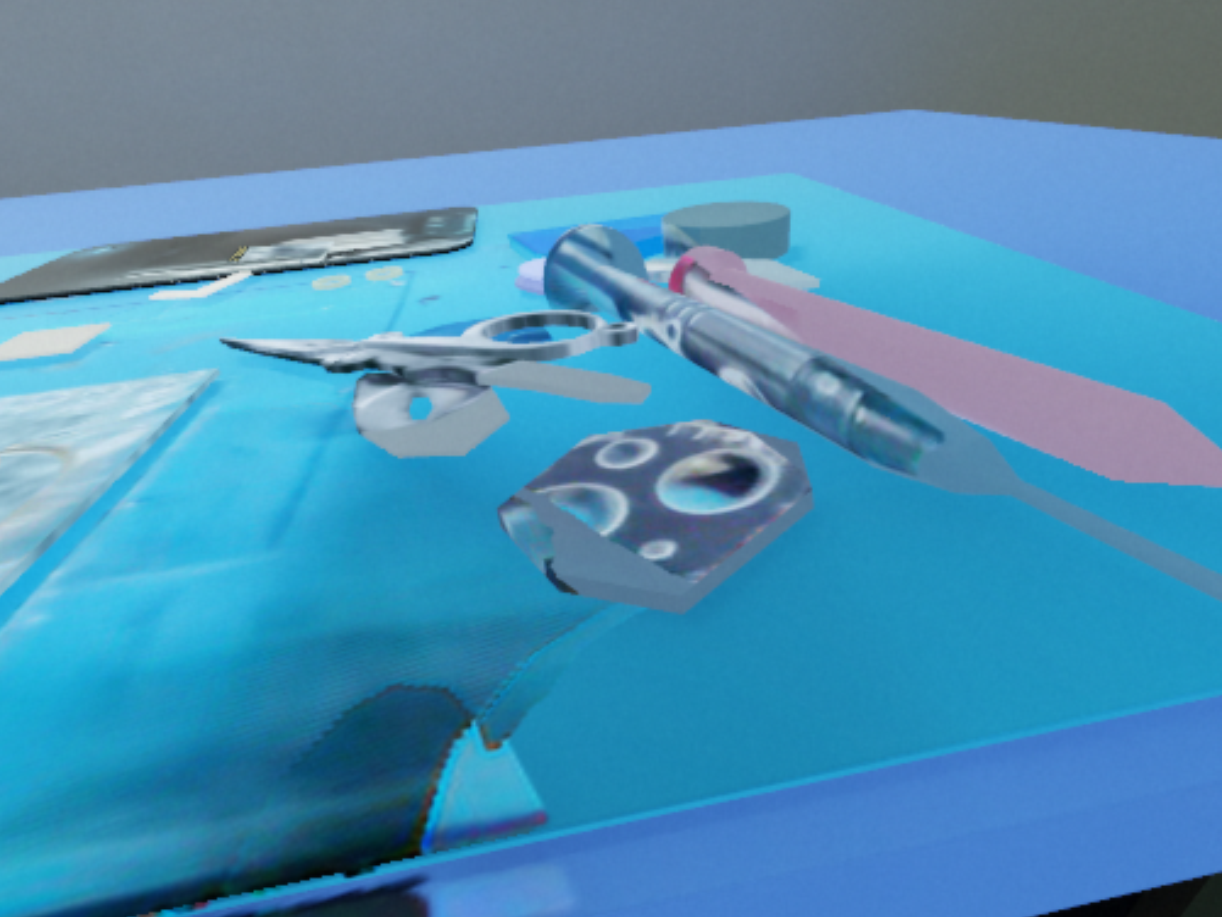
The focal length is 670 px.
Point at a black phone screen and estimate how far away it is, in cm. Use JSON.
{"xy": [447, 223], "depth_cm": 23.7}
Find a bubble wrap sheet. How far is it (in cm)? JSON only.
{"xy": [42, 467], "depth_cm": 9.9}
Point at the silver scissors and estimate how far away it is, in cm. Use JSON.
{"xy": [406, 357], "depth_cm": 12.0}
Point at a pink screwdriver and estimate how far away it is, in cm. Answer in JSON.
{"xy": [1089, 413], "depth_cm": 7.7}
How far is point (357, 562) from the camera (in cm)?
7.8
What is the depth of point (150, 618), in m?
0.072
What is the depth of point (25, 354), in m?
0.145
